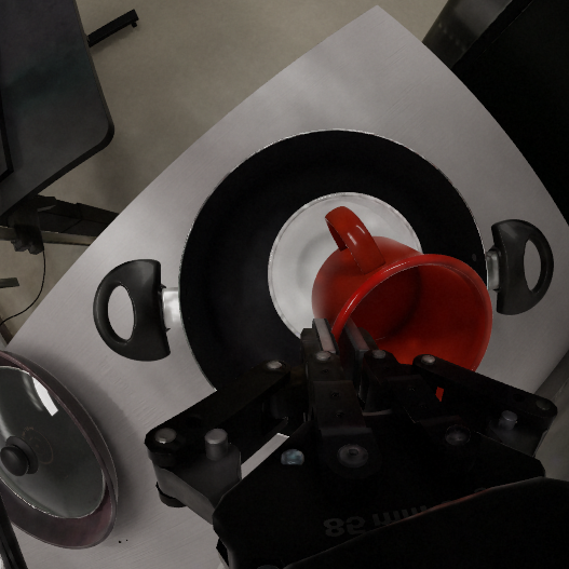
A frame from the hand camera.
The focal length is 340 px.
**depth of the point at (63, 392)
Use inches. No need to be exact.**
13

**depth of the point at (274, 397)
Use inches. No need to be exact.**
5

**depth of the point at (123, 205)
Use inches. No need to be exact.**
49

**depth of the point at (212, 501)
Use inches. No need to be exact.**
3

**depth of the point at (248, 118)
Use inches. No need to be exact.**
13

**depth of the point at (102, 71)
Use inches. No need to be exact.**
47

